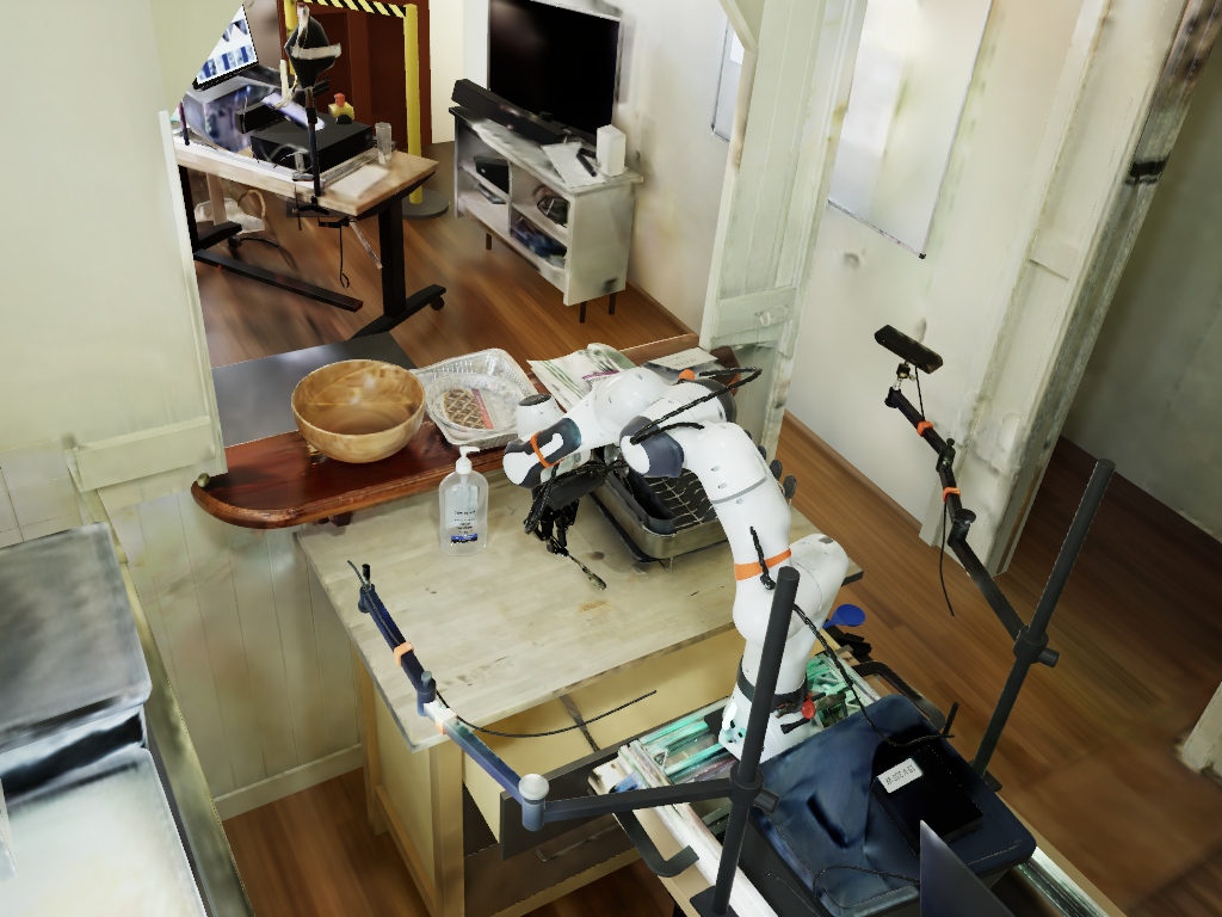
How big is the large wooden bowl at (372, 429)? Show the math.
Physical size: about 26.6 cm
Edges: (292, 411), (424, 411)
Size in pixels = 424 - 292 = 132 px
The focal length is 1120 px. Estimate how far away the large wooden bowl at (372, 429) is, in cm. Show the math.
Depth = focal length * physical size / size in pixels = 1120 * 26.6 / 132 = 225.7 cm
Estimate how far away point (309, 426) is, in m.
2.258
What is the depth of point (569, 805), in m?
1.551
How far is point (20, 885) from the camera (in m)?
1.594
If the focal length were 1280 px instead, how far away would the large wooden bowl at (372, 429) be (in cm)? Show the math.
Depth = focal length * physical size / size in pixels = 1280 * 26.6 / 132 = 257.9 cm
